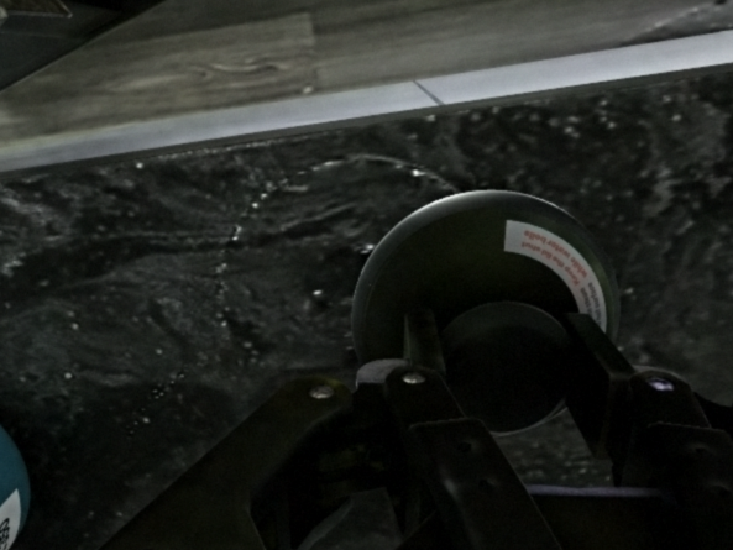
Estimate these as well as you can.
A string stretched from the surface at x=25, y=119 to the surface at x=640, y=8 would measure 103.2 centimeters.
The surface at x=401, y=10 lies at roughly 97.4 centimeters from the camera.
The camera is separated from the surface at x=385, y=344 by 17.8 centimeters.
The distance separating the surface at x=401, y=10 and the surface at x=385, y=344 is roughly 91.1 centimeters.
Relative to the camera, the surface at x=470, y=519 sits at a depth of 7.8 centimeters.
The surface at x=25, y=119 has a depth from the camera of 105.6 centimeters.
